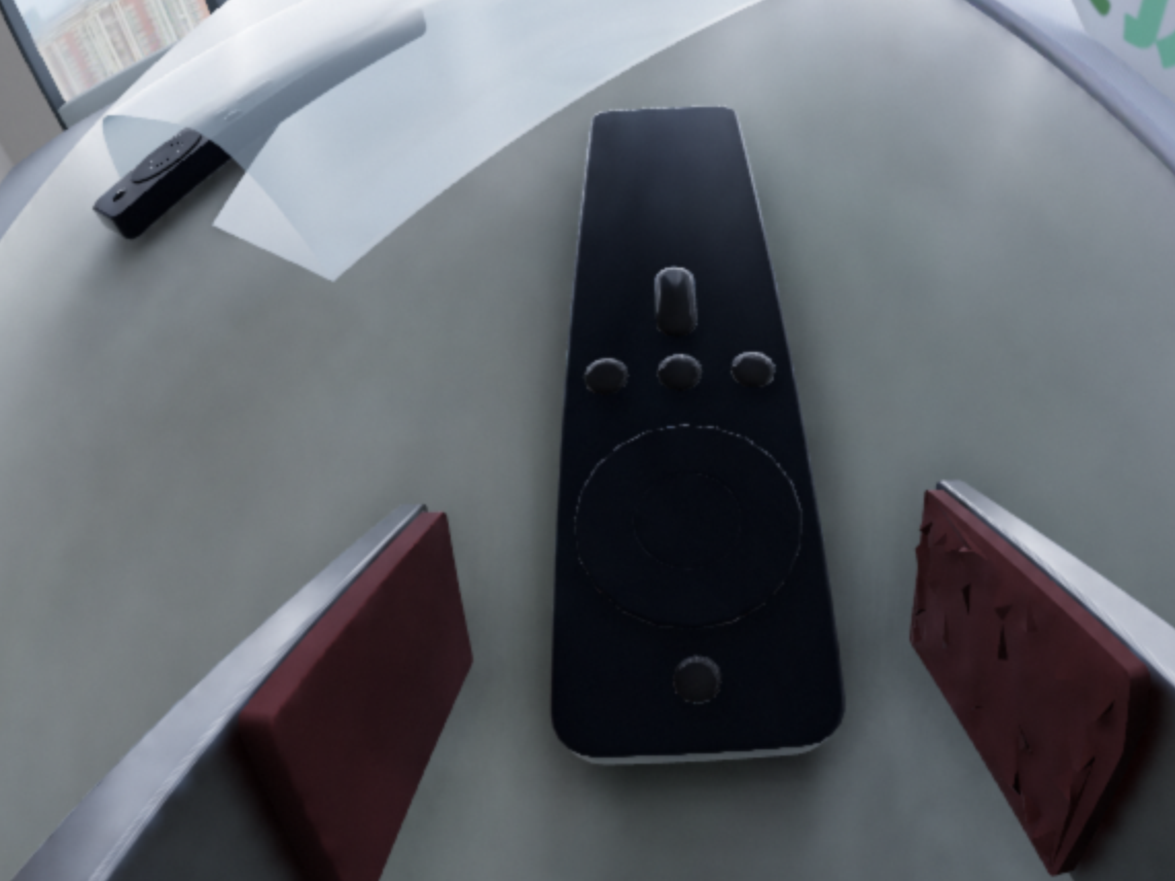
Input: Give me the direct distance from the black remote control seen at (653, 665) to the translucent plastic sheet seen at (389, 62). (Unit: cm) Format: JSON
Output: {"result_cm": 16.5}
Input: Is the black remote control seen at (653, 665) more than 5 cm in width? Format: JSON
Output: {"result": false}
